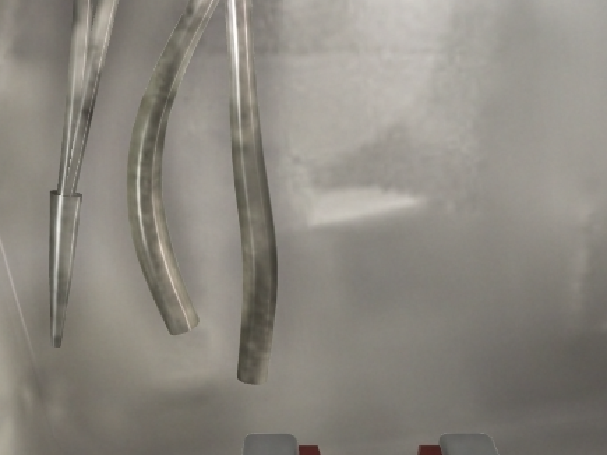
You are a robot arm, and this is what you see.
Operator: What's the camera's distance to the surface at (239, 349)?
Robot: 8.9 inches
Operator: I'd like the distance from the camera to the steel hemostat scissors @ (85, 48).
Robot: 8.0 inches
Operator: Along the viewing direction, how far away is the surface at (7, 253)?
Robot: 8.8 inches
